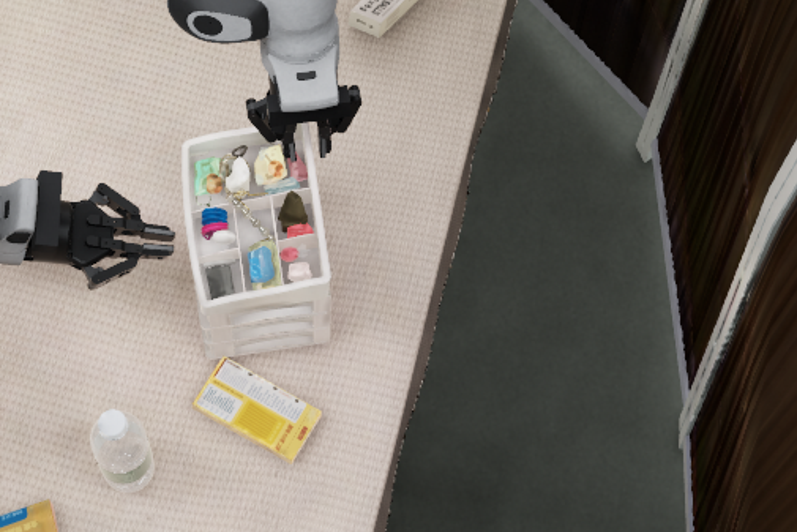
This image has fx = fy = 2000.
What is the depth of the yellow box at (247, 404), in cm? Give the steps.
Physical size ~ 14.4 cm
Edge pixels: (206, 381), (307, 438)
Apparent size = sqrt((307 - 206)**2 + (438 - 381)**2) = 116 px
Depth = focal length * physical size / apparent size = 2000 * 14.4 / 116 = 248.3 cm
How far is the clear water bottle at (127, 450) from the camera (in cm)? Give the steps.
Physical size ~ 6.0 cm
Edge pixels: (98, 462), (148, 442)
Apparent size = sqrt((148 - 98)**2 + (462 - 442)**2) = 54 px
Depth = focal length * physical size / apparent size = 2000 * 6.0 / 54 = 222.2 cm
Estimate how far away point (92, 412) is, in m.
2.466
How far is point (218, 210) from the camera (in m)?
2.369
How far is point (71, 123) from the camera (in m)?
2.618
